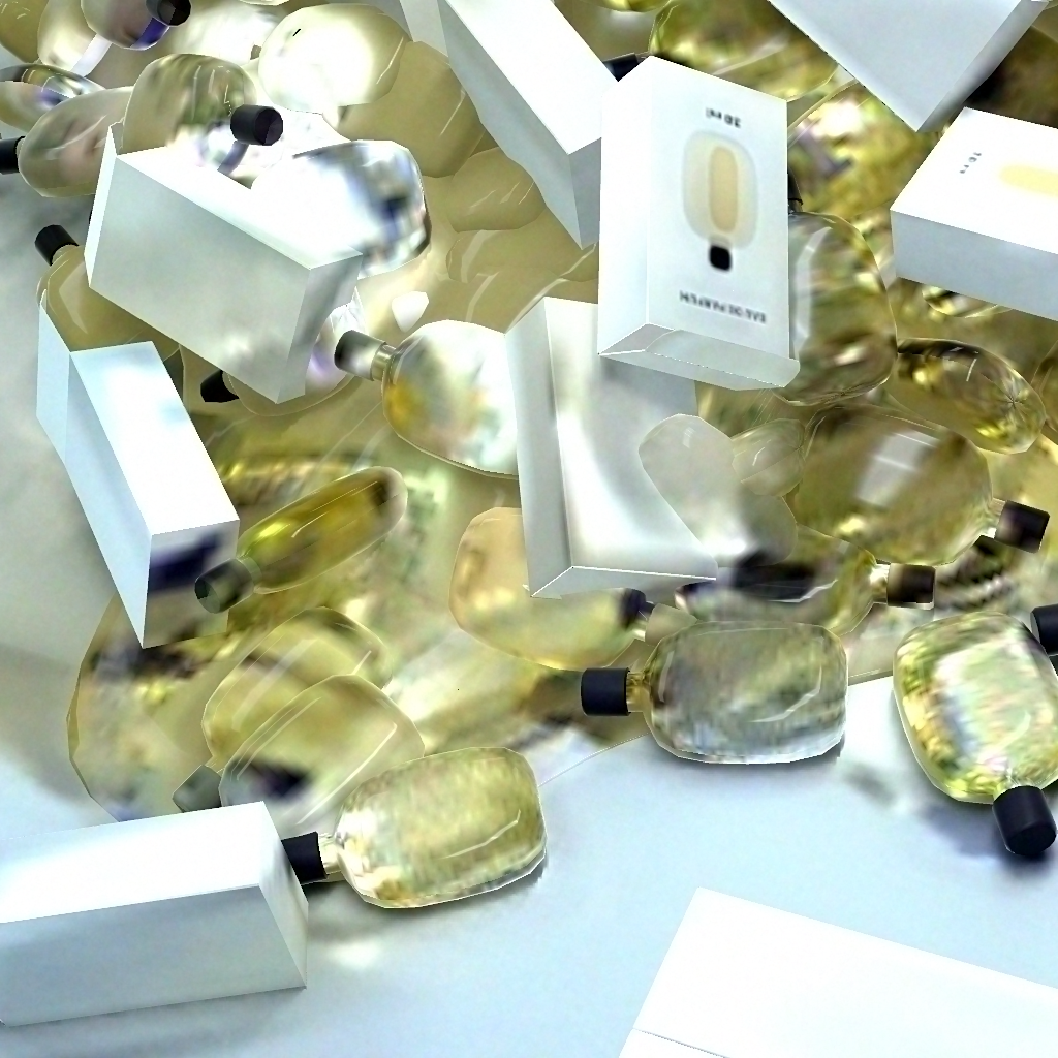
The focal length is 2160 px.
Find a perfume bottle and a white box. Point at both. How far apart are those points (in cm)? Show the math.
Perfume bottle: pixel (481, 814), depth ≈ 62.2 cm
White box: pixel (68, 954), depth ≈ 60.2 cm
Difference in the image plane ≈ 12.0 cm
Depth difference = 62.2 − 60.2 = 2.0 cm
Distance = √(difference in the image plane² + depth difference²) = √(12.0² + 2.0²) = 12.2 cm
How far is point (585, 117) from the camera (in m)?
0.686
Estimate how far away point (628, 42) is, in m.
0.757
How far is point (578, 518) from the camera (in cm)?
64.5
